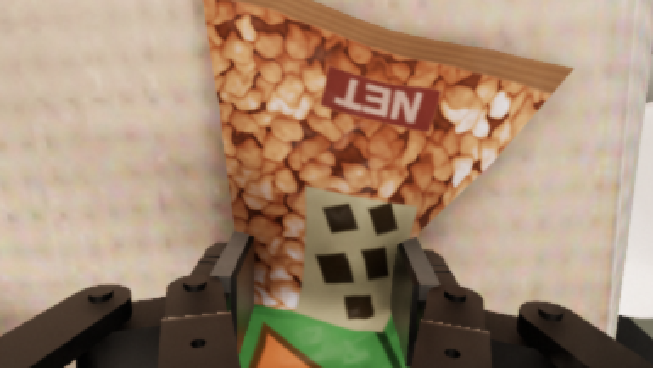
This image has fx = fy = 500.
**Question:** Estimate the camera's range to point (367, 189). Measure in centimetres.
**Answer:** 13.0 cm

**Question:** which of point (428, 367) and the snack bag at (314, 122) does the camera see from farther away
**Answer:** the snack bag at (314, 122)

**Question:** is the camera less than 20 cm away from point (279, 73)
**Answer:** yes

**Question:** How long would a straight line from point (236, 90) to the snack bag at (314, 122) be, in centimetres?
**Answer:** 2.5 cm

